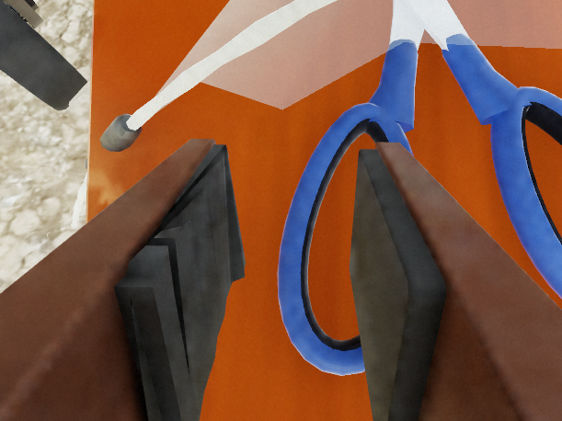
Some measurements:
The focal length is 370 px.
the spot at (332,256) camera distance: 9.1 cm
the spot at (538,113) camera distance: 8.8 cm
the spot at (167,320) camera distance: 3.5 cm
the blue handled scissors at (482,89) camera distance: 8.9 cm
